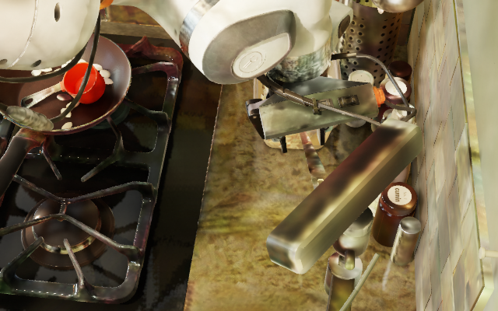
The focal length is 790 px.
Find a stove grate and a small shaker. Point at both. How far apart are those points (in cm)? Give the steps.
Stove grate: pixel (121, 156), depth ≈ 112.7 cm
Small shaker: pixel (407, 236), depth ≈ 101.2 cm
Difference in the image plane ≈ 39.6 cm
Depth difference = 112.7 − 101.2 = 11.5 cm
Straight-line distance = √(difference in the image plane² + depth difference²) = √(39.6² + 11.5²) = 41.2 cm
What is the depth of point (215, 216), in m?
1.11
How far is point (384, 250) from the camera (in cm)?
108.1
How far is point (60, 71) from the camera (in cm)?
70.6
